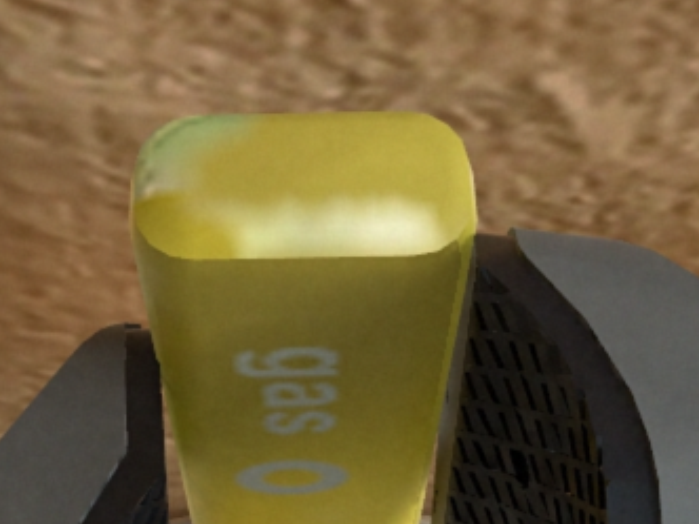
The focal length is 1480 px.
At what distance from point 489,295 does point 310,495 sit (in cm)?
4.2

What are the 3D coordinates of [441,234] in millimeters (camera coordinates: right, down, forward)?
(5, -2, 87)

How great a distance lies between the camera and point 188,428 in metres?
0.110

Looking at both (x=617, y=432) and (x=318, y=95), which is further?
(x=318, y=95)

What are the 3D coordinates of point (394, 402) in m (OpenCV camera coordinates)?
(0.003, 0.010, 0.105)

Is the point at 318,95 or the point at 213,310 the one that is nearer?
the point at 213,310

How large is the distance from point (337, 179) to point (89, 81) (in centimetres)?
6.4

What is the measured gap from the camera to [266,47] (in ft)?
0.467

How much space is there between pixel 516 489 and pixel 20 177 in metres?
0.088

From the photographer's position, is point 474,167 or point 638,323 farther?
point 474,167

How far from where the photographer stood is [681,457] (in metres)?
0.075

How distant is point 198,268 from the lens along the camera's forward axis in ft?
0.286

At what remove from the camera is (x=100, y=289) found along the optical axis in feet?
0.611

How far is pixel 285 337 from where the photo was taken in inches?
3.75

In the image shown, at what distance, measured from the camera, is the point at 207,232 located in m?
0.087

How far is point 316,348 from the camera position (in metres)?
0.097

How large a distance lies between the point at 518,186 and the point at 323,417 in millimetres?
66

